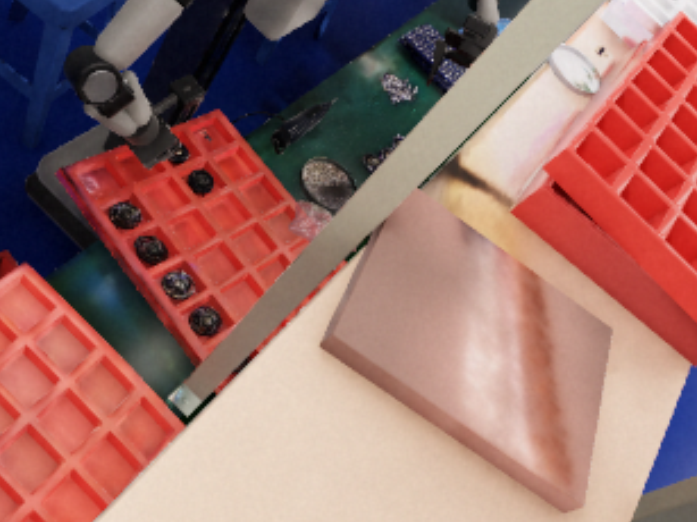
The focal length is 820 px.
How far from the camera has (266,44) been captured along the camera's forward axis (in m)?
2.74

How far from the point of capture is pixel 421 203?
0.91 m

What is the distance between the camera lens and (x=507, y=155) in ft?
3.56

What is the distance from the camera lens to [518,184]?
3.491ft

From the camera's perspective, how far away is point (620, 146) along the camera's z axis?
43.16 inches

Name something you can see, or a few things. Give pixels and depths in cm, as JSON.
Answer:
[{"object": "flat box", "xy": [423, 266], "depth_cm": 85.6}, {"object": "red compartment tray", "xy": [677, 191], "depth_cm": 105.8}, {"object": "white round plate", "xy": [582, 78], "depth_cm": 127.8}]

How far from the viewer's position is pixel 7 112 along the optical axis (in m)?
2.18

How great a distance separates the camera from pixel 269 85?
108.88 inches

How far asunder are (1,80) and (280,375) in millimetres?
1843

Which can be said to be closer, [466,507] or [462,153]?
[466,507]

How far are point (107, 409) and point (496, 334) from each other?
571mm

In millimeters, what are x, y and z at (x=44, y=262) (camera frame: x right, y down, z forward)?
(-767, 3, 2015)

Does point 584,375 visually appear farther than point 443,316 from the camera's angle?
Yes

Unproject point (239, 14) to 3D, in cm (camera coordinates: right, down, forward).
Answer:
(-22.7, -51.1, 169.0)

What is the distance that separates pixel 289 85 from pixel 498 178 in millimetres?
1880

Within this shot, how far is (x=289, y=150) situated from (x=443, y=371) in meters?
0.86

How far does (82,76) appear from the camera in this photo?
1.04 meters

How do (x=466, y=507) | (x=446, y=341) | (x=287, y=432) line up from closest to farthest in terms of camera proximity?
1. (x=287, y=432)
2. (x=466, y=507)
3. (x=446, y=341)
